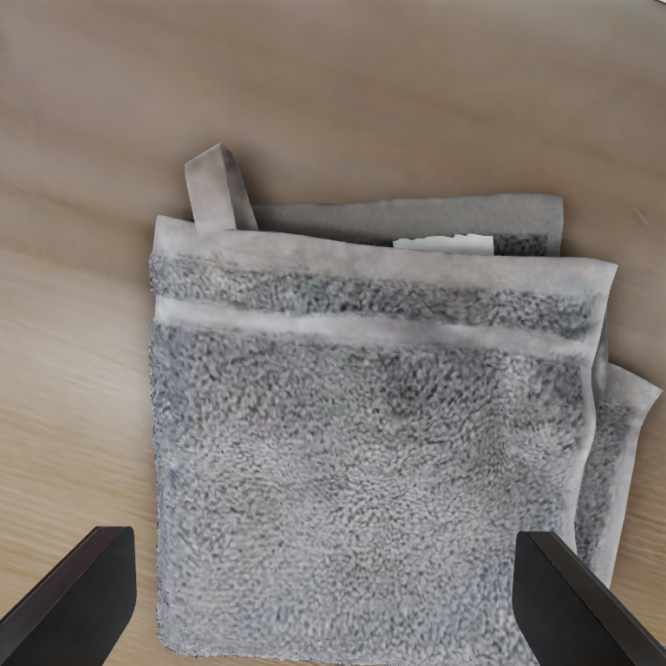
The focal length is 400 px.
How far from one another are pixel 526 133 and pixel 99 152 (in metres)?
0.168

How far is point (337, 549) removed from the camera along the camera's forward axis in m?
0.159

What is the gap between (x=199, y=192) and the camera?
132 mm

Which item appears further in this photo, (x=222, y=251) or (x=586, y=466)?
(x=586, y=466)

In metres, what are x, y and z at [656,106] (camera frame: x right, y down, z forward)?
(0.125, -0.088, 0.153)

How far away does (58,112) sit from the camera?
15.4cm

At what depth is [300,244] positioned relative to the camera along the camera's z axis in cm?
13.7

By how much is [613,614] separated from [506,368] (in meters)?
0.093

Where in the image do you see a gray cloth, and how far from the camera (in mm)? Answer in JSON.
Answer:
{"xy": [357, 450], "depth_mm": 149}

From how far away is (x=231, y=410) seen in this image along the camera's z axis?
0.148 m

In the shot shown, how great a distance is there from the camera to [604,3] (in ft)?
0.487

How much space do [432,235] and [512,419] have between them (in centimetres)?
7.8

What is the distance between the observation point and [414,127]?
0.155 m

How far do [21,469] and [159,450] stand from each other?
0.242 feet

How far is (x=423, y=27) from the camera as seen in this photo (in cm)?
15.0

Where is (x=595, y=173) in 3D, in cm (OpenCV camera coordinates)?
(10.4, -6.3, 15.6)
